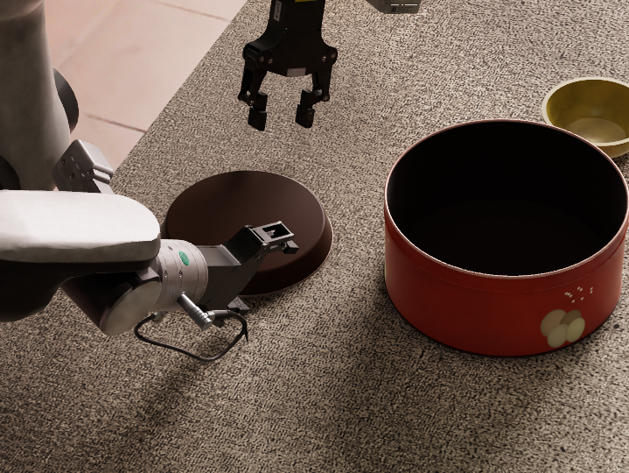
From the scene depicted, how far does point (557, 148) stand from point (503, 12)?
31.5 cm

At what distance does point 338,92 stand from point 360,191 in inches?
5.89

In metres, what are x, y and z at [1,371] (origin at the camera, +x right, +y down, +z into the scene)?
(-0.264, 0.114, 2.051)

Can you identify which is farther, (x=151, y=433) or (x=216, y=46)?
(x=216, y=46)

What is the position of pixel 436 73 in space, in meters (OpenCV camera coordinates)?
(0.118, -0.159, 2.356)

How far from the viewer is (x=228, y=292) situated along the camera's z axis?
6.597 feet

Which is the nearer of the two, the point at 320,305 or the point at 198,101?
the point at 320,305

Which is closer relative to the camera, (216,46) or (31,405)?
(31,405)

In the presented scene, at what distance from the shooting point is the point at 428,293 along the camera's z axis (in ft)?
6.695

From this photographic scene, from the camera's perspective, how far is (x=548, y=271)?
2.132m

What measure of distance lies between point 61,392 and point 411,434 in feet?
0.971

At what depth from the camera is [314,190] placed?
7.299 feet

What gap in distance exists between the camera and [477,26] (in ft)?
7.914

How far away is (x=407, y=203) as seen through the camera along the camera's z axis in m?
2.158

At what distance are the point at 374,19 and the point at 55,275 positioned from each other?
0.759m

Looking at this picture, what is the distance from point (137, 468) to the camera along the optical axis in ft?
6.448

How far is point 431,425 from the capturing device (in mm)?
1997
